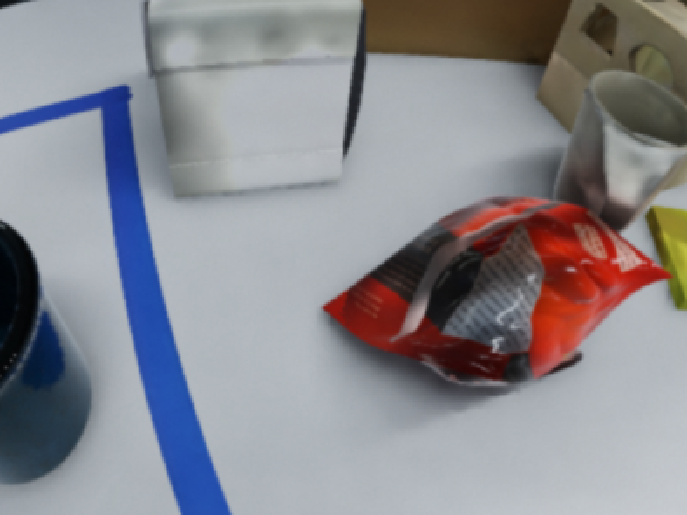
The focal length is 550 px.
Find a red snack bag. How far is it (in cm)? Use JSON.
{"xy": [510, 316], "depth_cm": 24.2}
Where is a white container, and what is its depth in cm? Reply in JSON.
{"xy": [225, 91], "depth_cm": 29.2}
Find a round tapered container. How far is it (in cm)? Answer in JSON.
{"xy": [646, 123], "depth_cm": 37.2}
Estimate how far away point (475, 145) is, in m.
0.432
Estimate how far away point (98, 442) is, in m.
0.226
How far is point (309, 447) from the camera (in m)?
0.251
